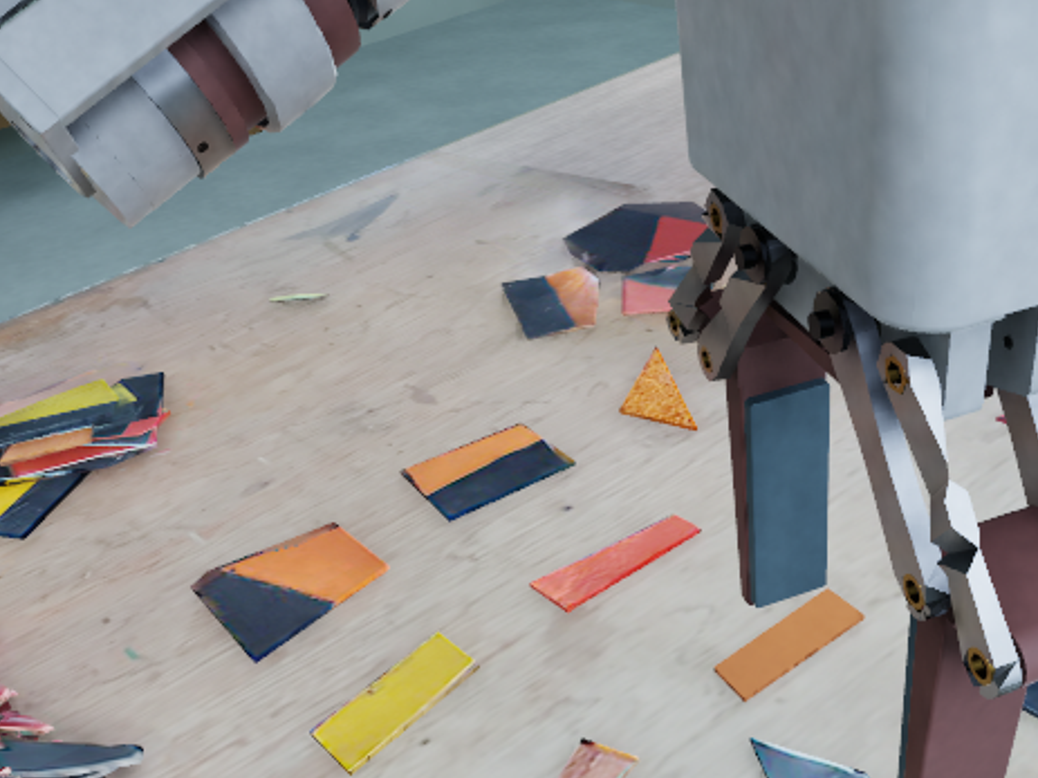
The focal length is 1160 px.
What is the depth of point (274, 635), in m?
0.382
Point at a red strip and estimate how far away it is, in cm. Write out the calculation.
Location: (606, 561)
Opposite edges: (547, 598), (696, 526)
Span in pixels = sqrt((696 - 547)**2 + (598 - 526)**2) = 165 px
Real span ~ 6.0 cm
Depth = focal length * real span / span in pixels = 1160 * 6.0 / 165 = 42.2 cm
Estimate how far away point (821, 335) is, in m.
0.184
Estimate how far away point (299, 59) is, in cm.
36.6
